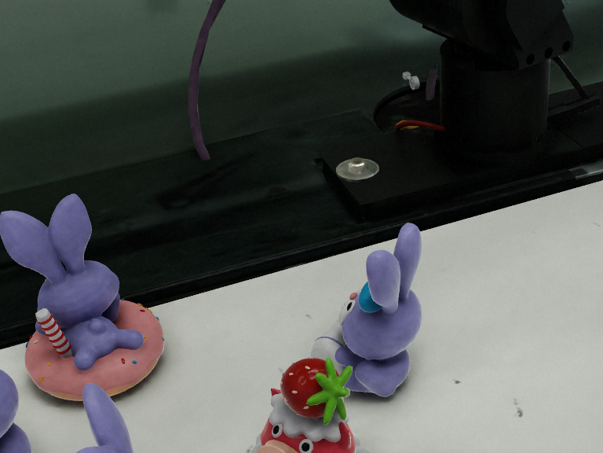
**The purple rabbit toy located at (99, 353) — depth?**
42.8 centimetres

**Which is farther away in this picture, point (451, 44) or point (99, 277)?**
point (451, 44)

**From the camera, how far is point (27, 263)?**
42.0 centimetres

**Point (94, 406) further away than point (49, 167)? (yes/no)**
no

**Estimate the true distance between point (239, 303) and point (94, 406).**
18.3 centimetres

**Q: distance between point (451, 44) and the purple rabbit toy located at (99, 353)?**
26.9 centimetres

